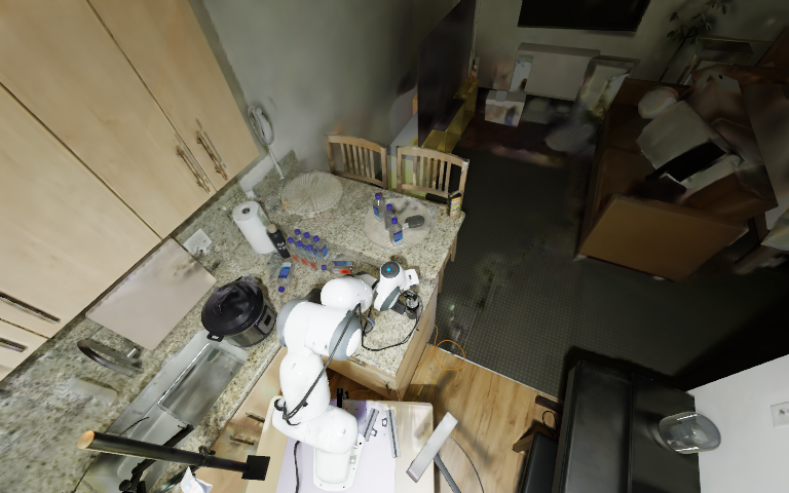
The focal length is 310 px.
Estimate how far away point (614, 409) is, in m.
1.309
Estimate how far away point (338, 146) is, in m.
2.542
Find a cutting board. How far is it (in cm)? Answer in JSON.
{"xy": [135, 296], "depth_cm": 138.5}
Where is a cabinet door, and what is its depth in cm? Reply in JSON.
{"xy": [134, 154], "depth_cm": 98.1}
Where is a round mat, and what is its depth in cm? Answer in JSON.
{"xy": [325, 189], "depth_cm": 195.5}
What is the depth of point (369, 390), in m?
2.133
